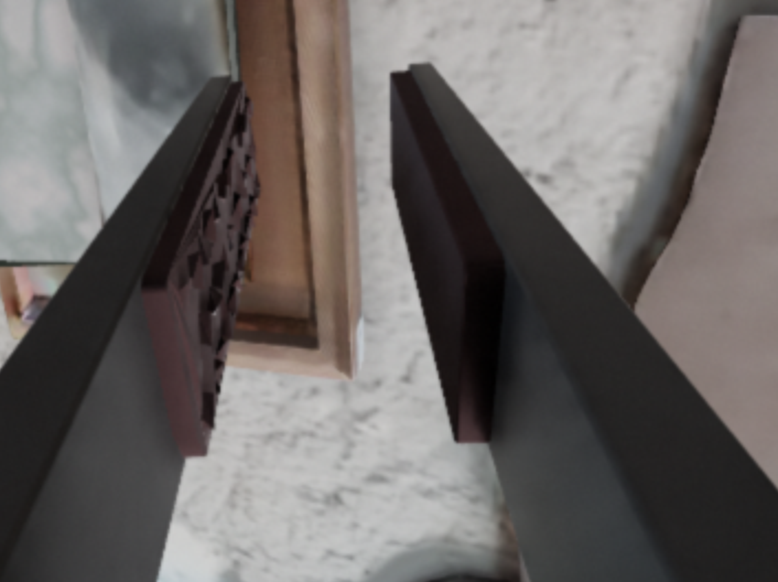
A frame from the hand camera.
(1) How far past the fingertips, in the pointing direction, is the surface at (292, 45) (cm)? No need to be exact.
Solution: 8cm from the fingertips.
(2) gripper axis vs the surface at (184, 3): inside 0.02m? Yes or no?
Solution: No
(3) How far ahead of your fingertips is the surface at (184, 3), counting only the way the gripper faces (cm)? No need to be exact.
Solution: 7cm along the approach axis.
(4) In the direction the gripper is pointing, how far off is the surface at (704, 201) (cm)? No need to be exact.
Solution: 4cm.
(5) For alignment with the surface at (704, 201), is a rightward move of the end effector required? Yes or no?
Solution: Yes
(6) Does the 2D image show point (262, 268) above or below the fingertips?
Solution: In the 2D image, point (262, 268) is below the fingertips.
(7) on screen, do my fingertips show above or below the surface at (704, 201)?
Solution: The fingertips appear above the surface at (704, 201) in the photo.
